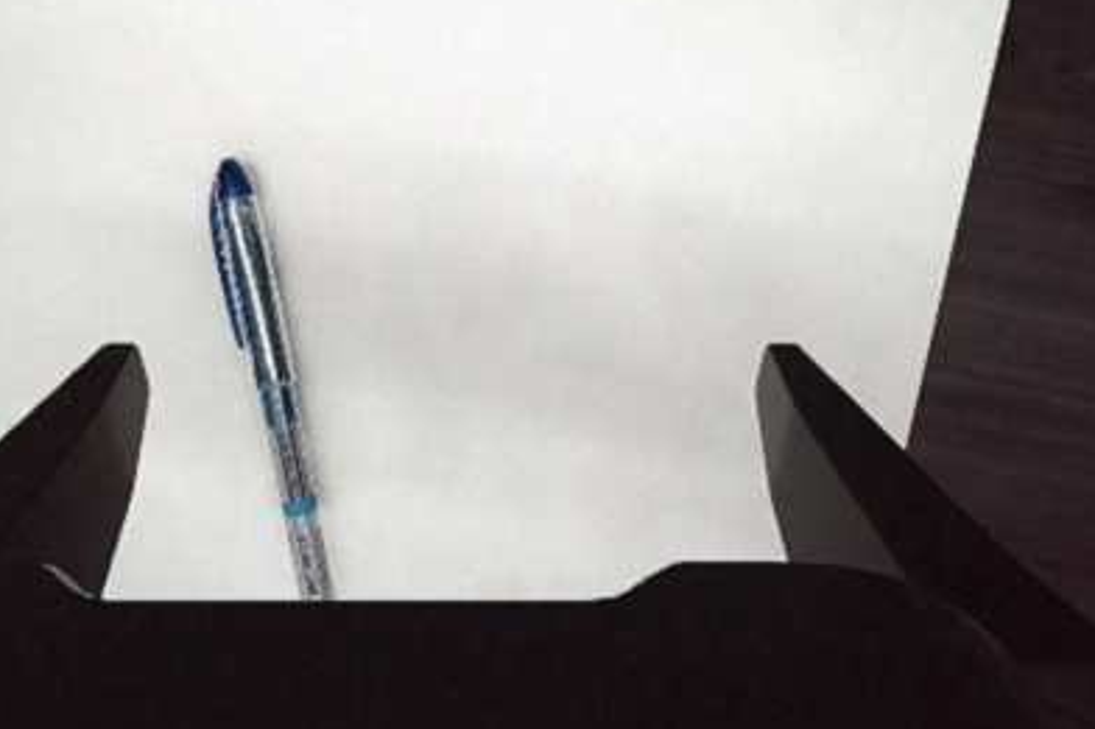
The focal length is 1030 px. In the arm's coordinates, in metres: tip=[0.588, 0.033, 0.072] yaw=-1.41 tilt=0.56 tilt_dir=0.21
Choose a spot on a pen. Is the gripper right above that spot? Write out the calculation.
Pen: at (297, 481)
Going straight down, the gripper lands at: (484, 245)
Error right in the picture ≈ -0.052 m
Error up in the picture ≈ -0.066 m
Picture right, in the arm's axes = (cos(yaw), sin(yaw)) = (cos(-1.41), sin(-1.41)) = (0.160, -0.987)
Picture up, in the arm's axes = (-sin(yaw), cos(yaw)) = (0.987, 0.160)
Move = error right · picture right + error up · picture up = -0.052 · (0.160, -0.987) + (-0.066) · (0.987, 0.160) = (-0.073, 0.041) m
Goal = tip + move = (0.588, 0.033) + (-0.073, 0.041) = (0.515, 0.074) m
Length of the move = √((-0.073)² + 0.041²) = 0.084 m
Lined up (within 0.02 m)? 0.084 ≥ 0.02, so no
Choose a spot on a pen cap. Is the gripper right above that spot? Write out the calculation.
Pen cap: at (247, 297)
Going straight down, the gripper lands at: (484, 245)
Error right in the picture ≈ -0.064 m
Error up in the picture ≈ -0.013 m
Picture right, in the arm's axes = (cos(yaw), sin(yaw)) = (cos(-1.41), sin(-1.41)) = (0.160, -0.987)
Picture up, in the arm's axes = (-sin(yaw), cos(yaw)) = (0.987, 0.160)
Move = error right · picture right + error up · picture up = -0.064 · (0.160, -0.987) + (-0.013) · (0.987, 0.160) = (-0.023, 0.061) m
Goal = tip + move = (0.588, 0.033) + (-0.023, 0.061) = (0.565, 0.094) m
Length of the move = √((-0.023)² + 0.061²) = 0.065 m
Lined up (within 0.02 m)? 0.065 ≥ 0.02, so no
